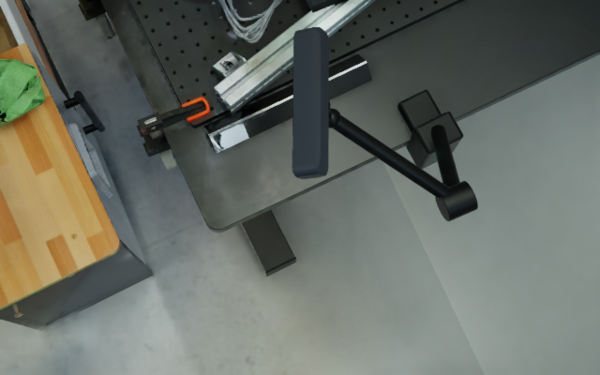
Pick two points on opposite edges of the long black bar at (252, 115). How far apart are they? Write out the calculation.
Actual span ~ 4.5 cm
Edges: (248, 106), (261, 132)
Span in the image = sqrt((261 - 248)**2 + (132 - 106)**2) = 29 px
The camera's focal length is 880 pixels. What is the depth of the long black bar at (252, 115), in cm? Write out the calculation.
Distance = focal length * actual span / span in the image = 880 * 4.5 / 29 = 136.6 cm
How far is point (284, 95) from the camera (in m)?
1.303
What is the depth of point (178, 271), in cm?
196.8
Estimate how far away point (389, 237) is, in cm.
199.4
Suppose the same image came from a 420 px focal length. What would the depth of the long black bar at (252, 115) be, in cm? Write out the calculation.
Distance = focal length * actual span / span in the image = 420 * 4.5 / 29 = 65.2 cm
